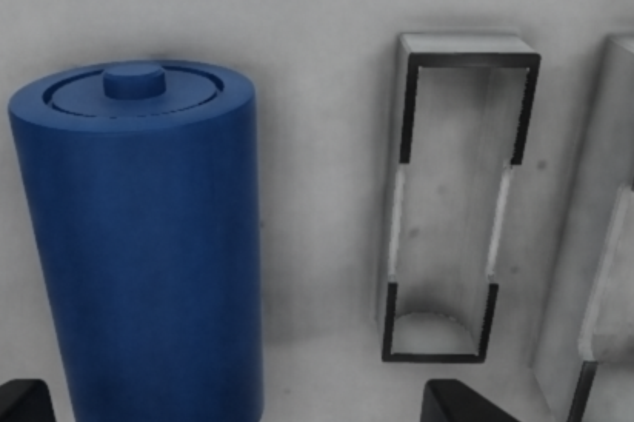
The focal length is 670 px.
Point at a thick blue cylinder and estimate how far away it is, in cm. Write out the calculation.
Position in the image: (166, 276)
Edge pixels: (43, 273), (261, 264)
Apparent span = sqrt((261 - 43)^2 + (273 - 264)^2) = 218 px
True span ≈ 3.1 cm
Distance from the camera = focal length * true span / apparent span = 670 * 3.1 / 218 = 9.5 cm
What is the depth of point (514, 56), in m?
0.092
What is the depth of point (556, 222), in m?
0.119
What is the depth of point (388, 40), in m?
0.104
